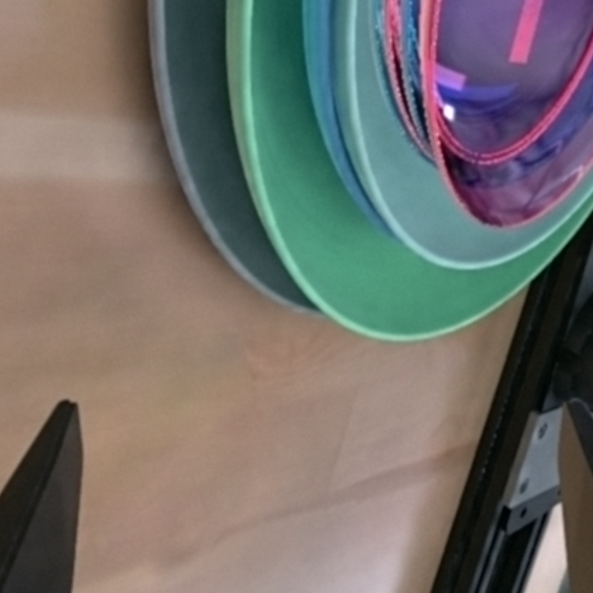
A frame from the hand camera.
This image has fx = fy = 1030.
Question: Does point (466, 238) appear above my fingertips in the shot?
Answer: yes

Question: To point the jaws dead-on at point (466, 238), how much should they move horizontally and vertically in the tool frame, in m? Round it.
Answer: 0.05 right / 0.06 down

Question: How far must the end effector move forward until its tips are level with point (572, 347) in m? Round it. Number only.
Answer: 0.27

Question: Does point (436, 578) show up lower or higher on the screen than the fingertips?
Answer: lower

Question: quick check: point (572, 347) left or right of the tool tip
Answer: right

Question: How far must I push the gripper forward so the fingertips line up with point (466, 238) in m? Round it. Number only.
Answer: 0.16

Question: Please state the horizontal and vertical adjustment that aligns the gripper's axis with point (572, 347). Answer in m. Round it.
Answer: 0.12 right / 0.17 down

